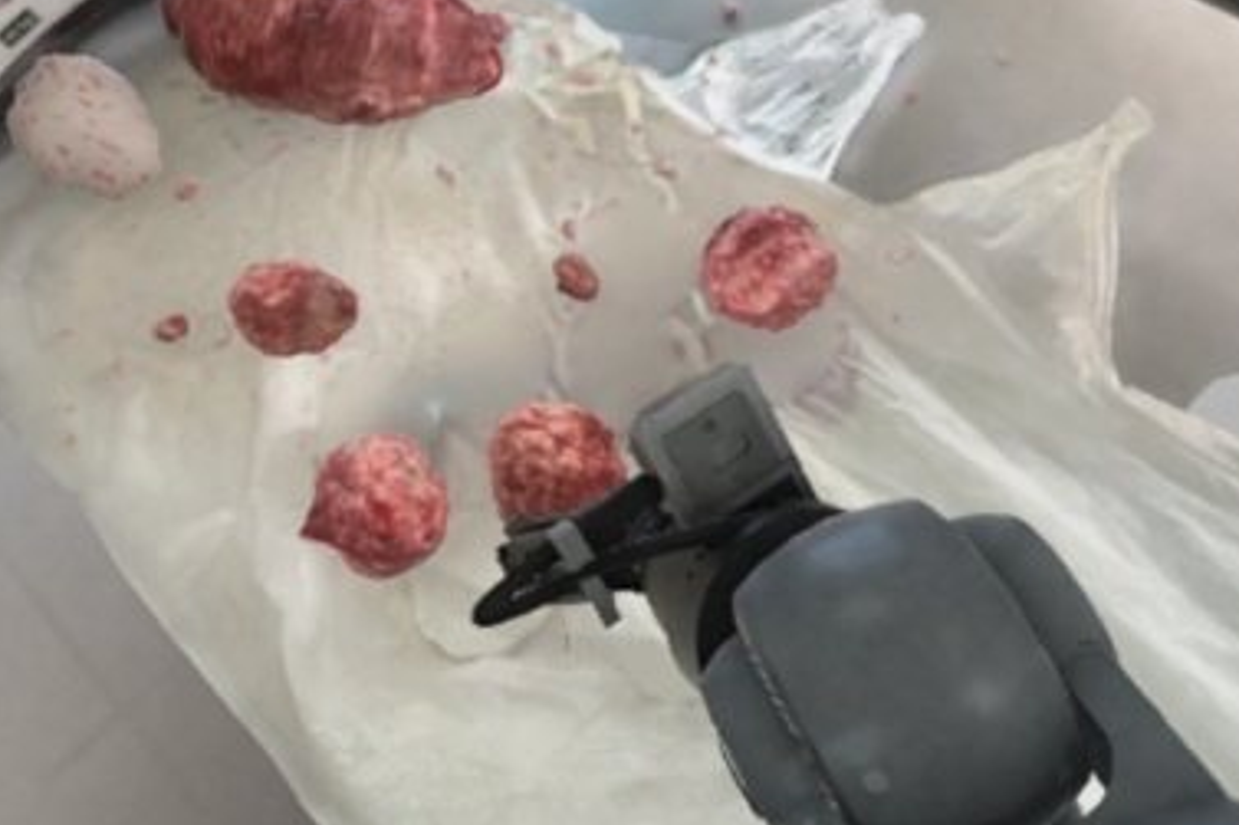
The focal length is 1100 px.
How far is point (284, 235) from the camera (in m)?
0.72
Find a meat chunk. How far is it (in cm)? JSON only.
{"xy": [267, 310], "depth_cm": 66.3}
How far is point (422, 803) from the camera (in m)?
0.55
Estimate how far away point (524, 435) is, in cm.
57.9
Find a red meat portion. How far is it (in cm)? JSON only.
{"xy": [379, 488], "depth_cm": 58.1}
